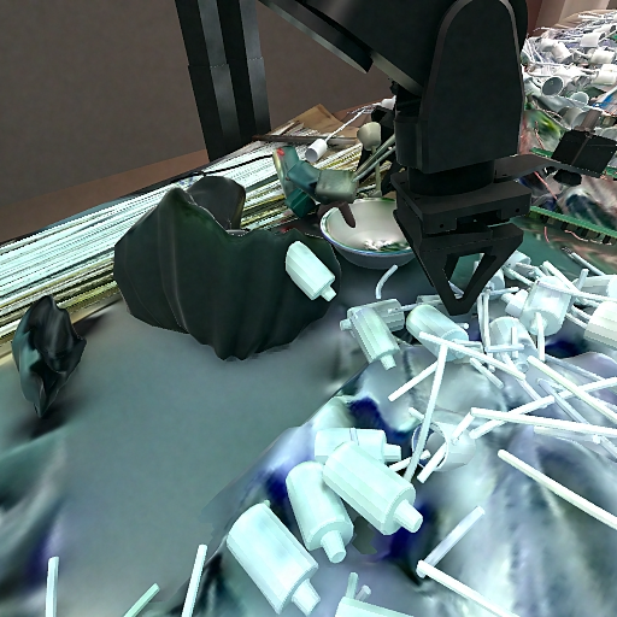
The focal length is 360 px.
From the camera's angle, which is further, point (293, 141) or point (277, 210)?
point (293, 141)

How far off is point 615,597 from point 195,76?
0.89 meters

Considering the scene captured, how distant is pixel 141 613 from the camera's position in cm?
17.1

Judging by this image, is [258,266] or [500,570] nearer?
[500,570]

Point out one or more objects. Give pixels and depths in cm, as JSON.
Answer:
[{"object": "black bag", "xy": [154, 271], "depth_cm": 31.6}]

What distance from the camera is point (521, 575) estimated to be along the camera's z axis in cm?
15.6

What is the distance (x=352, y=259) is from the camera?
379 mm

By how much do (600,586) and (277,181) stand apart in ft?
1.81

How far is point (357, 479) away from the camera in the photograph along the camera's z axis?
0.579 feet

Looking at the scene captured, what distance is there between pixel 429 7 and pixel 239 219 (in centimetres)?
26.3

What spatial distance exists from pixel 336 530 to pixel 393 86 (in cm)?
44.7

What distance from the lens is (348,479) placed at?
17.9 centimetres

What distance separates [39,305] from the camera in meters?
0.32

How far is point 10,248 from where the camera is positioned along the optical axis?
0.45 meters

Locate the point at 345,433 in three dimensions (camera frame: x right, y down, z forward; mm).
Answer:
(23, 77, 220)

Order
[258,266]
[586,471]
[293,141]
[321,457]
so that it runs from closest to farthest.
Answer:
[586,471]
[321,457]
[258,266]
[293,141]

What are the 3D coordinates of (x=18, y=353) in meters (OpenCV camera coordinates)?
(-0.240, 0.037, 0.295)

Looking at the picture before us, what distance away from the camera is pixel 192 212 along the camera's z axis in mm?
265
